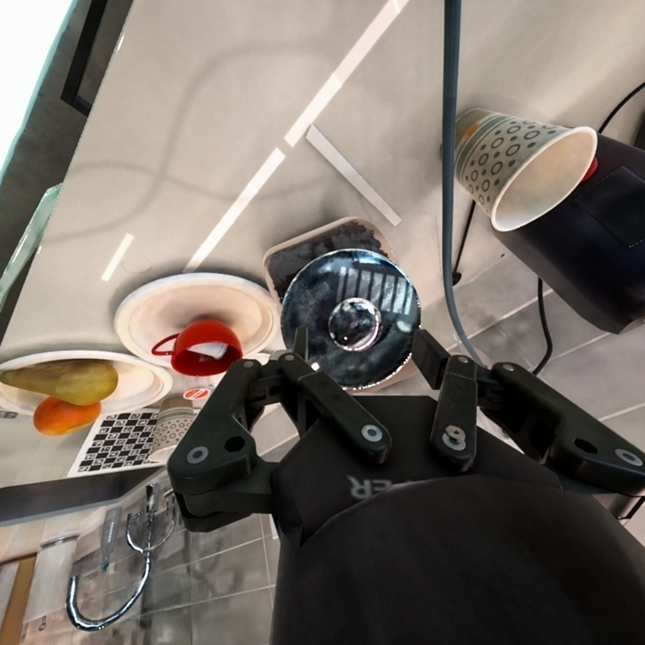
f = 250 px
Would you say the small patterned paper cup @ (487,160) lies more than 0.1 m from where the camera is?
Yes.
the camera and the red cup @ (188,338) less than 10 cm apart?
No.
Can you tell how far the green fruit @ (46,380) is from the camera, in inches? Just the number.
12.7
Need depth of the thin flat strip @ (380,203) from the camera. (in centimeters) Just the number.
31.7
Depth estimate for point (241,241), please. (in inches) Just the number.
11.8
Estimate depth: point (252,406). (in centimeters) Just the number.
11.7
